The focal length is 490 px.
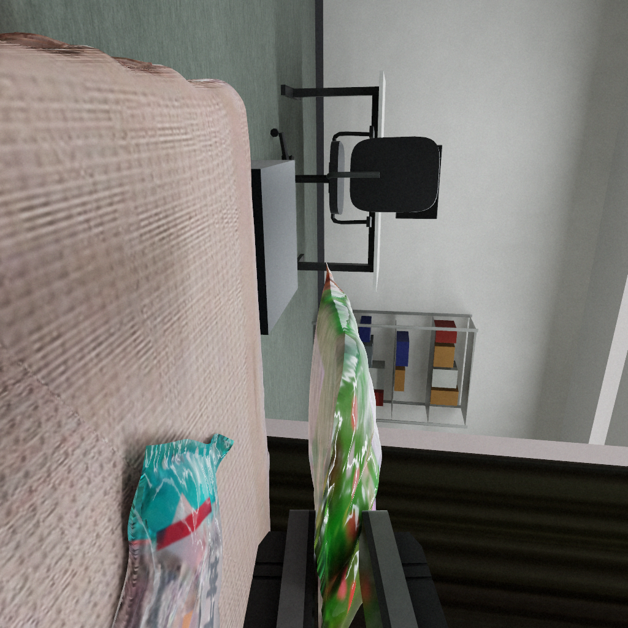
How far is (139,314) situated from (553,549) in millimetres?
898

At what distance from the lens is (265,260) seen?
1233 millimetres

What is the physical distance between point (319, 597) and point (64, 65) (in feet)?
0.733

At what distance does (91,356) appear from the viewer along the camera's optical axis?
23.1 centimetres

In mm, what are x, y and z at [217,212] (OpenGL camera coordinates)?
(-77, 81, -390)

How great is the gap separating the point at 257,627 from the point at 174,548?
0.674 ft

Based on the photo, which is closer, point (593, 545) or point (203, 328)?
point (203, 328)

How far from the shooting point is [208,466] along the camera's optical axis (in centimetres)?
35.9

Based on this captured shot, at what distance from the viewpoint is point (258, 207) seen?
3.870 ft

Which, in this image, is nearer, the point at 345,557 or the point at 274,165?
the point at 345,557

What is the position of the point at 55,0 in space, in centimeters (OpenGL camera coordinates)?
(-63.4, 77.0, -120.5)

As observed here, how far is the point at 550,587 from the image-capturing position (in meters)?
0.851

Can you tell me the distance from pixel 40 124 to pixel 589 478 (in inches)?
40.39

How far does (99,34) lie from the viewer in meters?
1.389

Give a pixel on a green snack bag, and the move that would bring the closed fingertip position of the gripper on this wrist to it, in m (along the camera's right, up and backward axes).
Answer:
(343, 386), offset (0.000, 0.046, 0.017)

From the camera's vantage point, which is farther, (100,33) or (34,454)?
(100,33)

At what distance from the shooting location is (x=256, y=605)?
102 millimetres

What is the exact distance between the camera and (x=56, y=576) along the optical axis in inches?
8.37
